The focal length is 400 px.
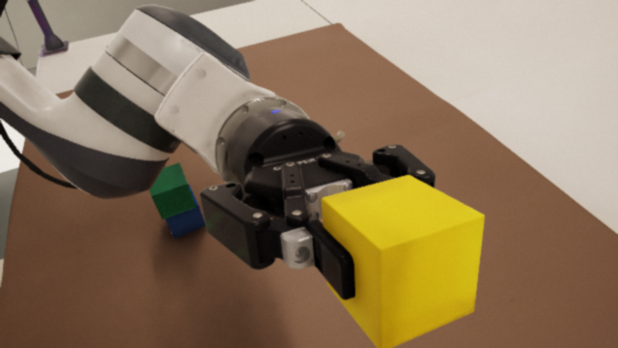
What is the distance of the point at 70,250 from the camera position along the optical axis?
1.929 feet

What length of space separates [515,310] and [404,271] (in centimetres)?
41.2

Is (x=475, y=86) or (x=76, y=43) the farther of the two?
(x=76, y=43)

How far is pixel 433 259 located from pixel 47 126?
0.317 m

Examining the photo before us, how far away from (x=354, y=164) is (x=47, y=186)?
661mm

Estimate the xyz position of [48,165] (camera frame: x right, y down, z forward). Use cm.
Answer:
(-47.7, -1.5, 73.4)

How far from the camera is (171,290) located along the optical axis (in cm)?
53.1

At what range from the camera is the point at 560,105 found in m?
0.768

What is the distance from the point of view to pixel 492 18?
1.090 m

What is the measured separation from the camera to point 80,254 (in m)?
0.581

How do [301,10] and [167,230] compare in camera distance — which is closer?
[167,230]

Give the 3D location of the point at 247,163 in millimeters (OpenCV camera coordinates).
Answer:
(-40, -7, 264)

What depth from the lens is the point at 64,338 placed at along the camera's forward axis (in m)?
0.490

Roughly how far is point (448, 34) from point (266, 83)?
0.506m

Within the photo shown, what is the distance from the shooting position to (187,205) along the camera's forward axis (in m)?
0.556

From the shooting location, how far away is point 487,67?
0.909 metres

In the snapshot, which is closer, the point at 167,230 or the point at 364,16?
the point at 167,230
